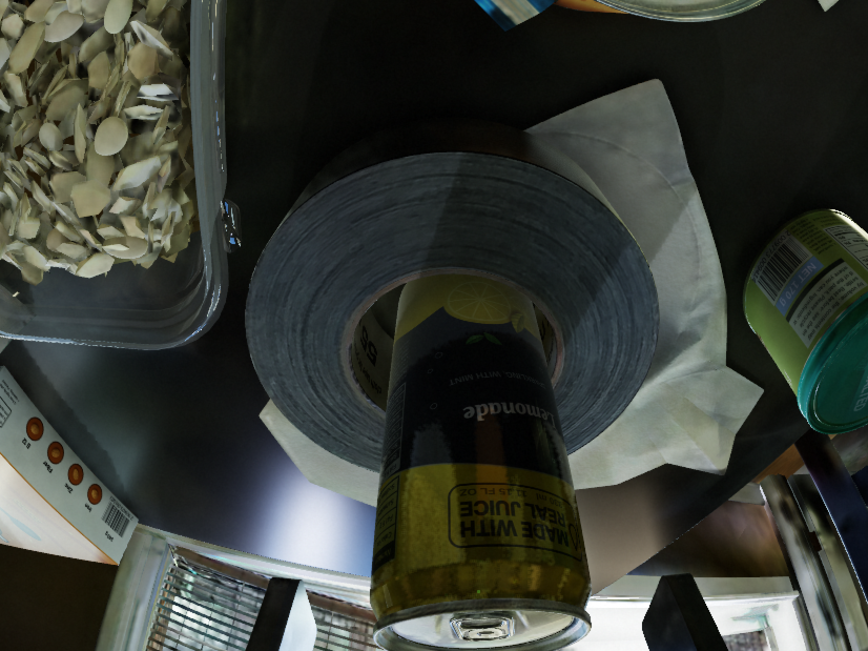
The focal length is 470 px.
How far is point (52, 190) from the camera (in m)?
0.107
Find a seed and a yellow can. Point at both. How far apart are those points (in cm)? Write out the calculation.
Seed: pixel (111, 130), depth ≈ 9.5 cm
Yellow can: pixel (458, 409), depth ≈ 12.3 cm
Difference in the image plane ≈ 12.5 cm
Depth difference = 12.3 − 9.5 = 2.8 cm
Distance = √(difference in the image plane² + depth difference²) = √(12.5² + 2.8²) = 12.8 cm
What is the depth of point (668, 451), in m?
0.273
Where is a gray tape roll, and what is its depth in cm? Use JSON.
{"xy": [296, 300], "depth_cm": 15.0}
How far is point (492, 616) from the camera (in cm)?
9.6
